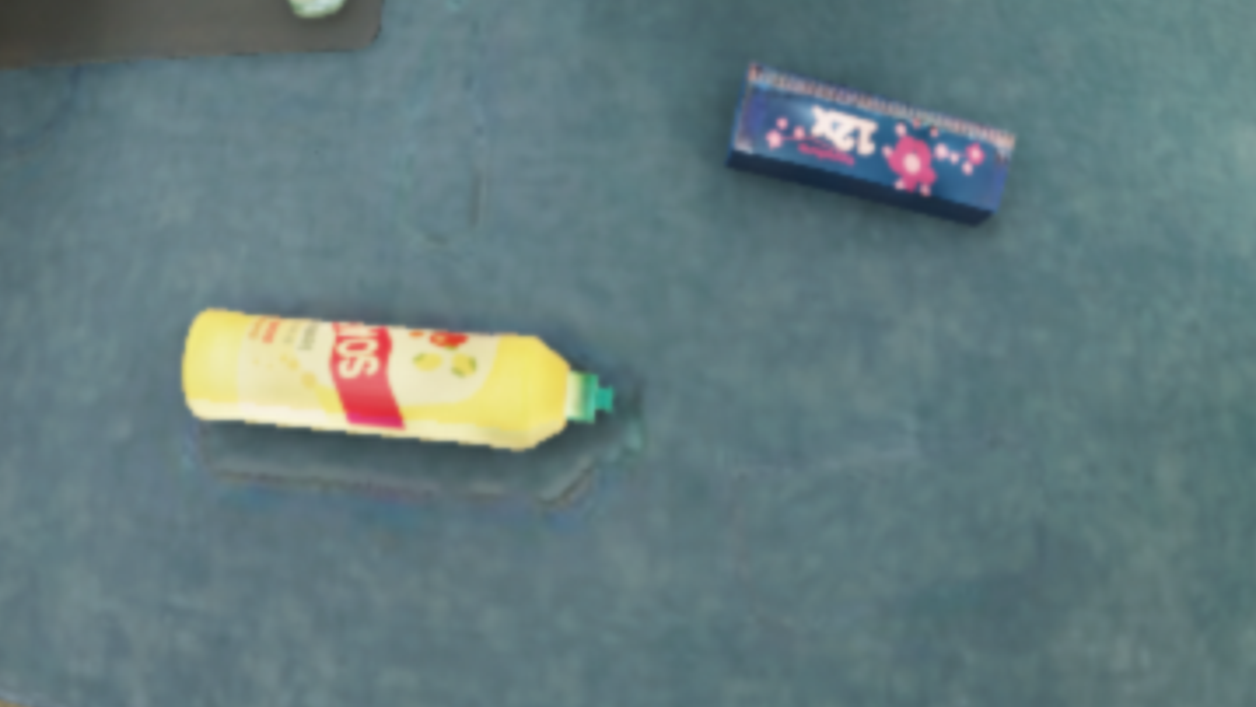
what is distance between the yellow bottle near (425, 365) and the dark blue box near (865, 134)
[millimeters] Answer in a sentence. Measured in 3D, the distance from the yellow bottle near (425, 365) to the dark blue box near (865, 134) is 271 millimetres.
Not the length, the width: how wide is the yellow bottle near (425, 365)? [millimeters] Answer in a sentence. The yellow bottle near (425, 365) has a width of 55 millimetres.
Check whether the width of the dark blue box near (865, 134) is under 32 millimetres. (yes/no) No.
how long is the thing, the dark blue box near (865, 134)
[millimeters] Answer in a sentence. The longest measurement of the dark blue box near (865, 134) is around 159 millimetres.
